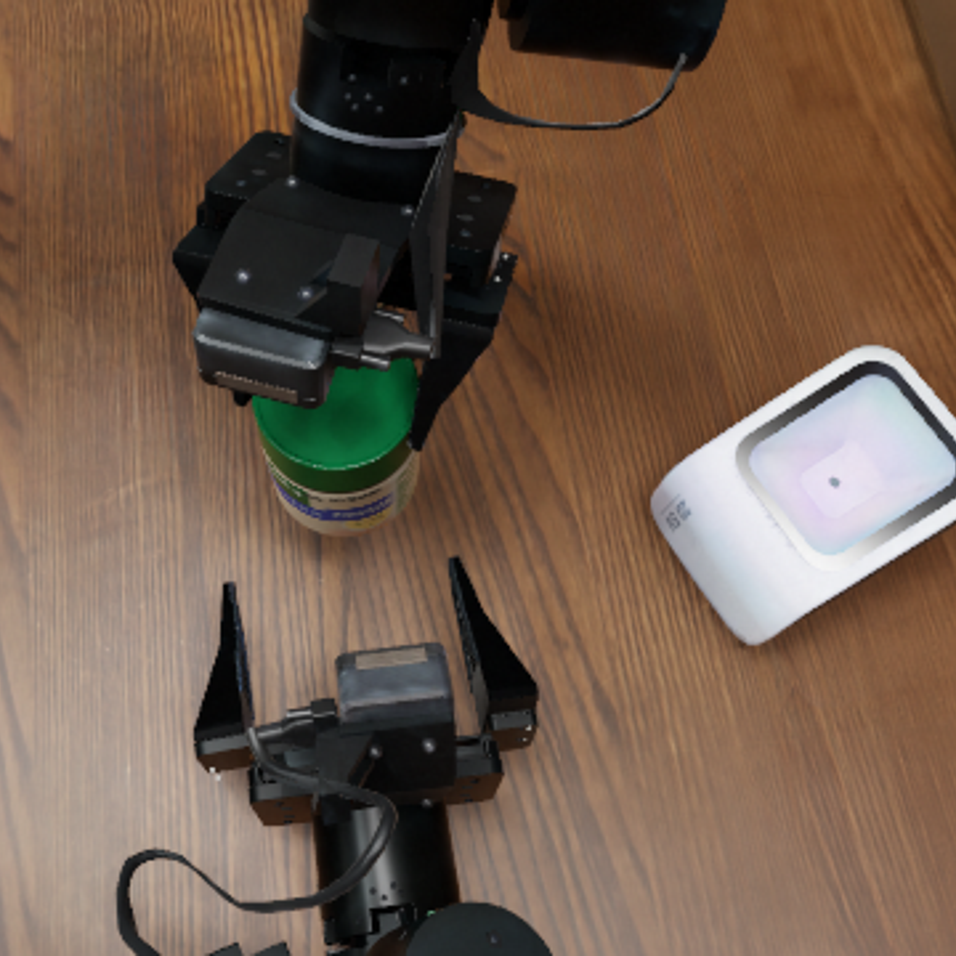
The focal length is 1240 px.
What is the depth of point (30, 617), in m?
0.621
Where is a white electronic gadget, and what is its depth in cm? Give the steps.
Location: (760, 543)
Opposite edges: (693, 576), (944, 408)
Size in pixels = sqrt((944 - 693)^2 + (576 - 408)^2) = 302 px
Physical size ≈ 13.5 cm
Depth = focal length * physical size / size in pixels = 1240 * 13.5 / 302 = 55.4 cm
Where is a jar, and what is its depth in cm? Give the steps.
Location: (357, 513)
Opposite edges: (276, 492), (413, 492)
Size in pixels = 413 - 276 = 137 px
Physical size ≈ 6.0 cm
Depth = focal length * physical size / size in pixels = 1240 * 6.0 / 137 = 54.3 cm
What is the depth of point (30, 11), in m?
0.758
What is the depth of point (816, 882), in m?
0.566
